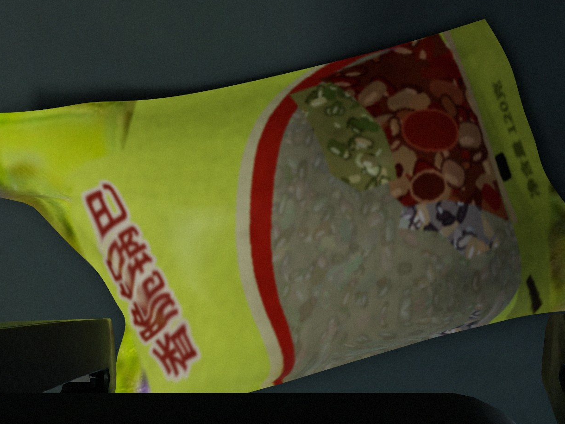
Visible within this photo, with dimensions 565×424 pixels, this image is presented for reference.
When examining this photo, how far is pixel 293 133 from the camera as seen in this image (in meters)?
0.199

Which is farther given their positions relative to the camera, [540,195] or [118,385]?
[118,385]

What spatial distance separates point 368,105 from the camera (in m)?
0.200

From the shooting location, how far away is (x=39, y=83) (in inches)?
8.93

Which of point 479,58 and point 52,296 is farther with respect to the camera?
point 52,296

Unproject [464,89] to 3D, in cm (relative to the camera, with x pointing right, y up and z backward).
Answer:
(6.4, 4.3, -20.8)

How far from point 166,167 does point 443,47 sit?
10.6cm

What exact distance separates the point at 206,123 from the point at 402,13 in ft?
0.264

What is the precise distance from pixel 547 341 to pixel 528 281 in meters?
0.119

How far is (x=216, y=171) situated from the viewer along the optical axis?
0.199 metres

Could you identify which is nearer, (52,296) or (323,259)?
(323,259)

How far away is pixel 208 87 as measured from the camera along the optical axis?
22.5 centimetres

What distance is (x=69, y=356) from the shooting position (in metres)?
0.086

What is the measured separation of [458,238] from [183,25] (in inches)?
4.93

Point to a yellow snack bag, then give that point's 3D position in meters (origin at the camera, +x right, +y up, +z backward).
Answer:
(263,239), at (-0.007, -0.009, -0.201)

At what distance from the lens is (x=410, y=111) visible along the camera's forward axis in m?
0.199

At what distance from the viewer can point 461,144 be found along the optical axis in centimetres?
20.3

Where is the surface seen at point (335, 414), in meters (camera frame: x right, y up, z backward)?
(0.003, -0.011, -0.032)
